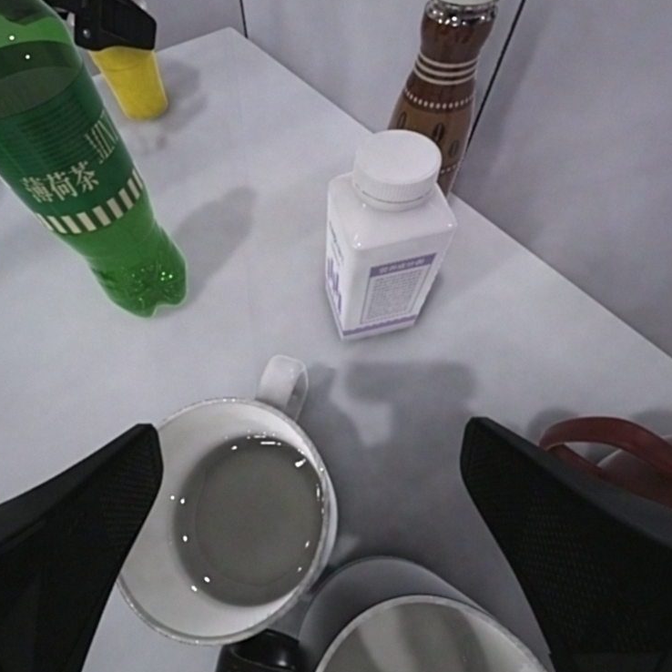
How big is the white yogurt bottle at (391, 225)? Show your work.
True size ≈ 12.4 cm
Opposite edges: (391, 130), (391, 330)
Apparent size = 330 - 130 = 200 px
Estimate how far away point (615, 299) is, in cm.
25.6
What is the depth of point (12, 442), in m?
0.240
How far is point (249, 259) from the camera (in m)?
0.300
